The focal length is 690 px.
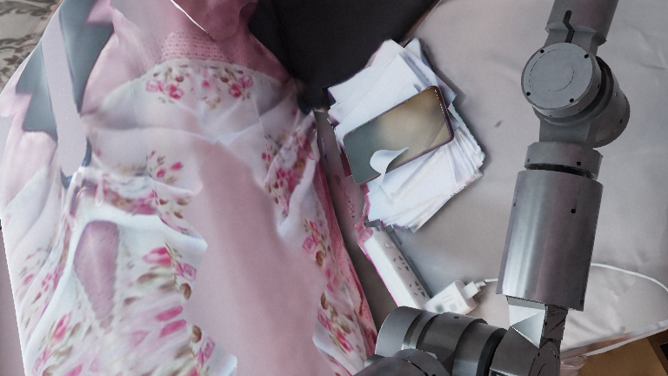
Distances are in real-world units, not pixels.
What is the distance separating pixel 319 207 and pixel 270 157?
0.339 ft

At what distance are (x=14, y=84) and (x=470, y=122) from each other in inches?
31.54

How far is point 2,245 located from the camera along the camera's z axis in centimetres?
203.4

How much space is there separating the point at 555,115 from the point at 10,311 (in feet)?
6.021

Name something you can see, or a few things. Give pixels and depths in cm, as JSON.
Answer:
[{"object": "white power strip", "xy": [377, 248], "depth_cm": 95.0}, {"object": "white paper sheet", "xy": [379, 164], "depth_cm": 93.5}, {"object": "white phone charger", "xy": [460, 298], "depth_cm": 87.3}]

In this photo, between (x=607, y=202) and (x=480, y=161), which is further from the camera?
(x=480, y=161)

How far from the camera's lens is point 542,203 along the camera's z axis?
22.31 inches

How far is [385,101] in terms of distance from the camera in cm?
96.1

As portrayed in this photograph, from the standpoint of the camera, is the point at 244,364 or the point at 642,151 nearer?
the point at 642,151

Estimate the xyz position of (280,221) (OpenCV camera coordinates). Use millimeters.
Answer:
(-72, 45, 924)

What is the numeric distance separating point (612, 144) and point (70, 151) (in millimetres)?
758

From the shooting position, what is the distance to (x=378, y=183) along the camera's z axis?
37.52 inches

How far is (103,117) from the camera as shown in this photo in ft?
3.204

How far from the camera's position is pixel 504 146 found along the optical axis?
860mm

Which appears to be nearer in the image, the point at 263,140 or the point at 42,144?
the point at 263,140

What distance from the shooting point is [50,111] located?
1095mm

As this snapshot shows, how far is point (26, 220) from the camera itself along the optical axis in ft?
3.753

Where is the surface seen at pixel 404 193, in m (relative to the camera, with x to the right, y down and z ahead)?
(0.096, 0.008, 0.942)
